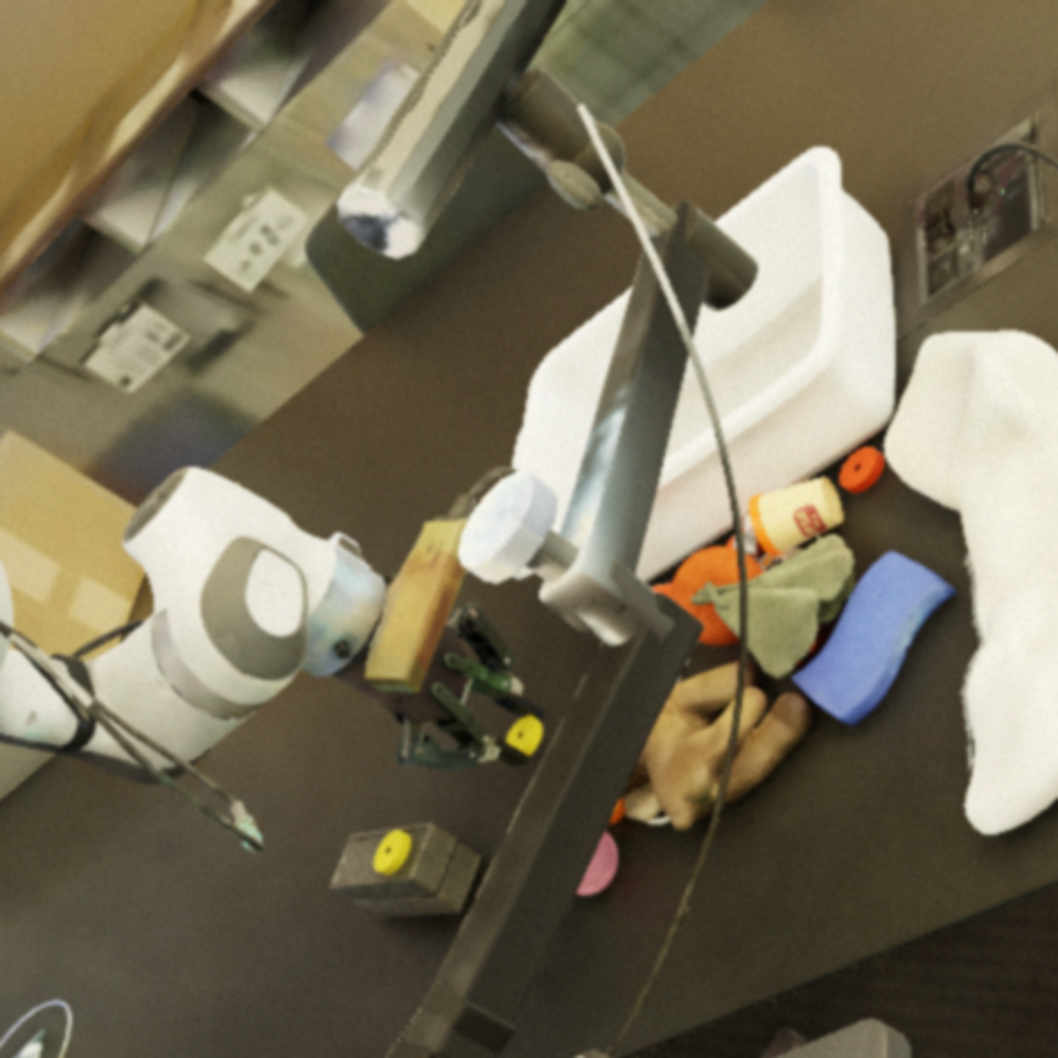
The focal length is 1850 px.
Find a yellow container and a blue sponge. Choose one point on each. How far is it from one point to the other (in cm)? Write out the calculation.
Yellow container: pixel (795, 506), depth ≈ 132.3 cm
Blue sponge: pixel (894, 607), depth ≈ 120.4 cm
Gap across the image ≈ 8.7 cm
Depth gap = 132.3 − 120.4 = 11.9 cm
Straight-line distance = √(gap across the image² + depth gap²) = √(8.7² + 11.9²) = 14.7 cm
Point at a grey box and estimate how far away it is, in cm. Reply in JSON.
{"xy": [368, 880], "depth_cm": 145.7}
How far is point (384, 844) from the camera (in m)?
1.452
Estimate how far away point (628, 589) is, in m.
0.550
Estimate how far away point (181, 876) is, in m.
1.894
